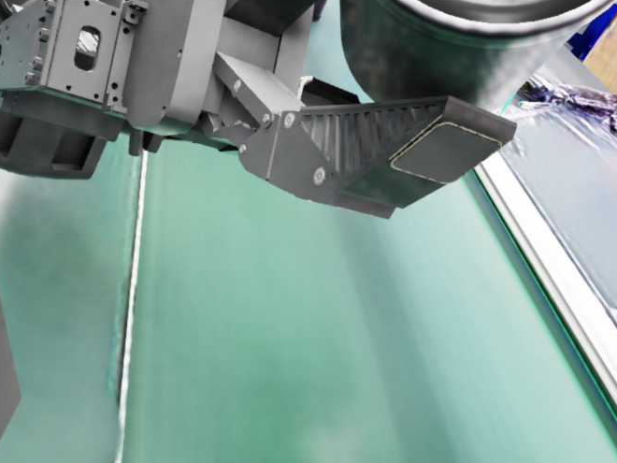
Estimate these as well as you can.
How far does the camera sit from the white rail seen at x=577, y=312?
69.9 cm
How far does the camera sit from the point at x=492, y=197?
84.2 cm
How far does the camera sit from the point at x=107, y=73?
31.8 cm
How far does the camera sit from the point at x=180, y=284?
49.7 cm
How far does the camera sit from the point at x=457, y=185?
84.0 cm
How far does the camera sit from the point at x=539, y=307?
69.0 cm
